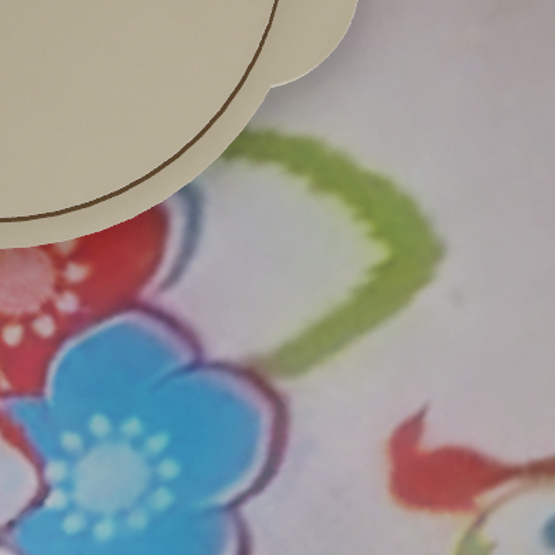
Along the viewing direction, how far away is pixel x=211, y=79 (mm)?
~154 millimetres.
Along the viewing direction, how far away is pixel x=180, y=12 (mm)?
~153 millimetres.
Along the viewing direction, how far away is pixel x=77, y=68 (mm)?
~152 millimetres.
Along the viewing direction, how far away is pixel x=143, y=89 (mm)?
~153 millimetres.
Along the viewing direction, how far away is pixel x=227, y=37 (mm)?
~154 millimetres.
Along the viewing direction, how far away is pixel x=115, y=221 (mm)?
~156 millimetres.
